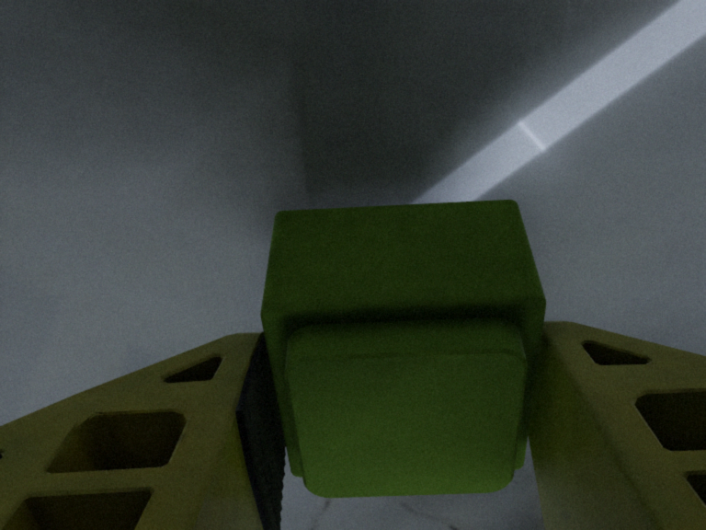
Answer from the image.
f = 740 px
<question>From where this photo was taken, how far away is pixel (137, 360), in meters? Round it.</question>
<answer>0.15</answer>
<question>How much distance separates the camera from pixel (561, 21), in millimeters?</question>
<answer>104</answer>
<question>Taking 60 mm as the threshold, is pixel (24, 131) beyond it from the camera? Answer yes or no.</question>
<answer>yes</answer>
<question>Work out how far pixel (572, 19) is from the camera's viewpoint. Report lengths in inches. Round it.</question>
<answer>4</answer>
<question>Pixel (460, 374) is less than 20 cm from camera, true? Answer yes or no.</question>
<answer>yes</answer>
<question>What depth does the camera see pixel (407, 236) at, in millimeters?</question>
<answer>90</answer>
